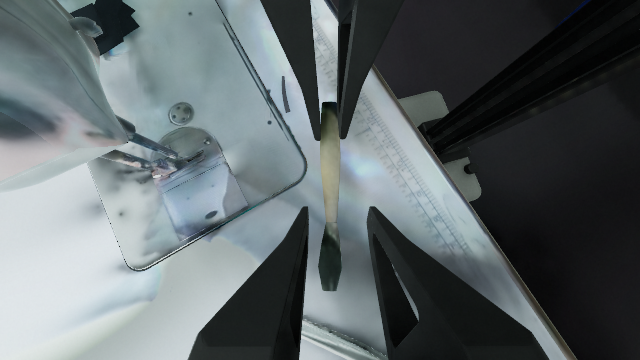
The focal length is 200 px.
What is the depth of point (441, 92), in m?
1.037
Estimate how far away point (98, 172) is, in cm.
18.1
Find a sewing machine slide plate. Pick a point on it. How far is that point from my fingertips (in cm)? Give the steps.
Where the fingertips would meet: pixel (338, 213), depth ~ 12.0 cm
Sewing machine slide plate: pixel (216, 201), depth ~ 17.7 cm
Ahead = object depth - fingertip depth = 17.7 - 12.0 = 5.7 cm
Right of the fingertips ~ -10.1 cm
Down from the fingertips ~ -0.1 cm
Straight-line distance = sqrt(ahead**2 + right**2 + down**2) = sqrt(5.7**2 + (-10.1)**2 + (-0.1)**2) = 11.6 cm
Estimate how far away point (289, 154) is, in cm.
18.7
